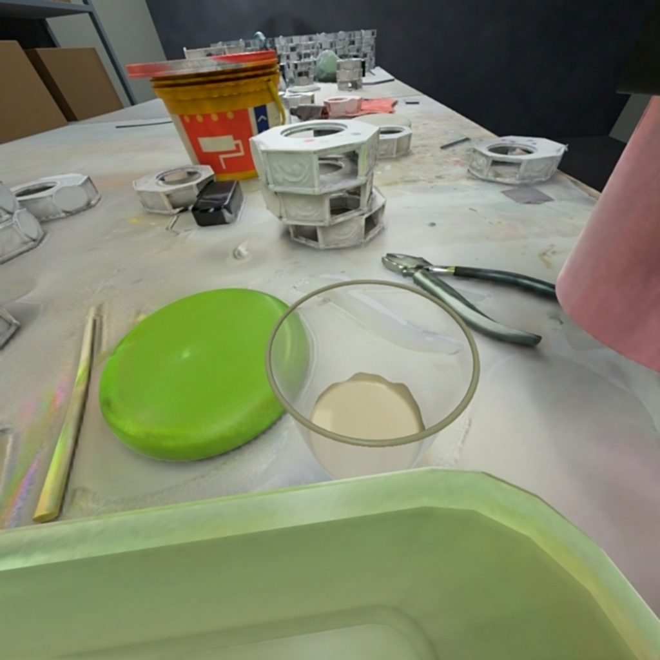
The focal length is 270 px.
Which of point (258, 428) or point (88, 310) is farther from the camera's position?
point (88, 310)

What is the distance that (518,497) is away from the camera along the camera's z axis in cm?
6.0

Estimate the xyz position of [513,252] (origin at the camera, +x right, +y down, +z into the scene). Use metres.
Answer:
(0.191, -0.080, 0.282)

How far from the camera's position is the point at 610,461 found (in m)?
0.144

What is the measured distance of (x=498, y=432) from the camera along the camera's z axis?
15.8 centimetres

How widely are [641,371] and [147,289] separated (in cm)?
41.6

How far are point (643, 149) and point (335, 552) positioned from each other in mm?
152

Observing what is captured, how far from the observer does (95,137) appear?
36.29 inches

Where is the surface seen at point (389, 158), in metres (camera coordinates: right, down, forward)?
(0.116, -0.333, 0.524)

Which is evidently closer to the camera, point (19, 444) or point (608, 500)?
point (608, 500)

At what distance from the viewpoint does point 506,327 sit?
0.199 metres

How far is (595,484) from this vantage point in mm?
137

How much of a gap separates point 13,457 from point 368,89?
5.679ft

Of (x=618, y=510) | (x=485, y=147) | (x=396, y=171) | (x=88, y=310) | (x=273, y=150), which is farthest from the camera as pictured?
(x=396, y=171)

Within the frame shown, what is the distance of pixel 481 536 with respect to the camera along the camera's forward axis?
61 mm

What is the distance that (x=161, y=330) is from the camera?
209 millimetres

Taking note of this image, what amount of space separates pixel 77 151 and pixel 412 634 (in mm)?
1211
